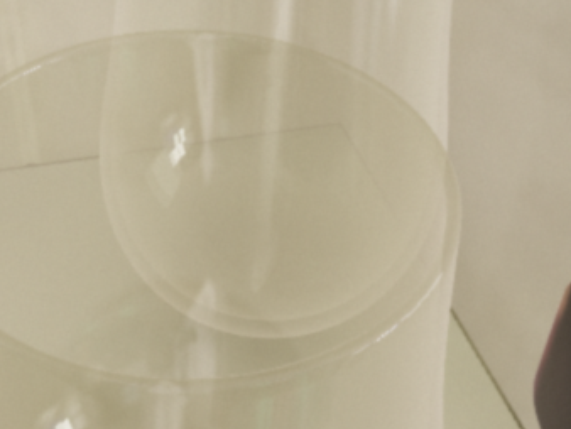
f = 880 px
From the viewpoint of this photo, the point at (489,93) is 21.6 cm away.
The distance from the camera to the point at (522,323) is 21.8 cm.
The clear glass located at (141,276) appears at a camera distance of 18.5 cm.
